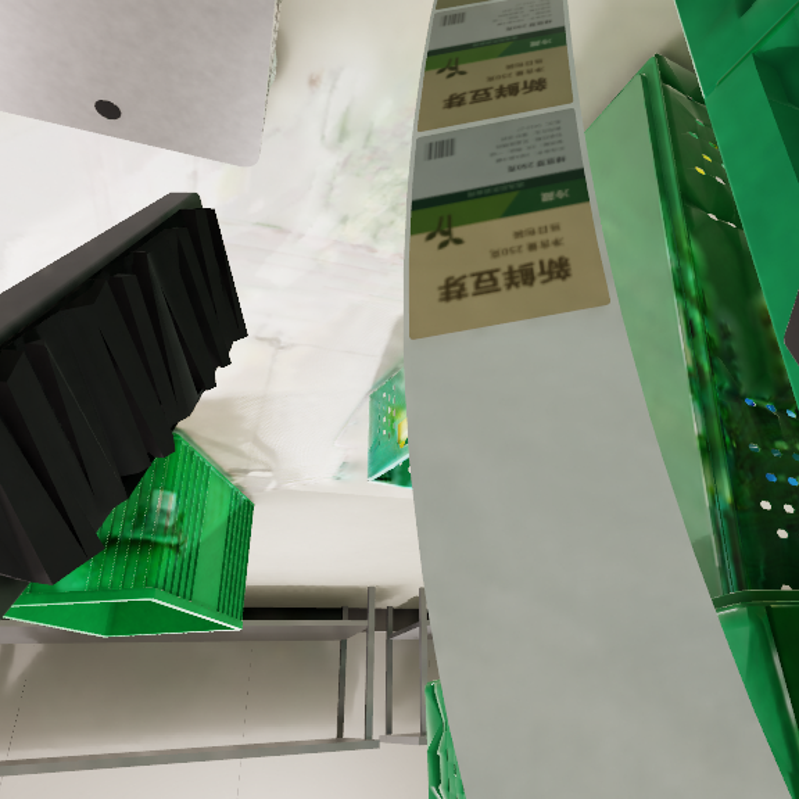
fingertip approach offset of the spot at <423, 114> - 16 cm
the white label strip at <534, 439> range from camera - 15 cm
the spot at <731, 70> camera depth - 27 cm
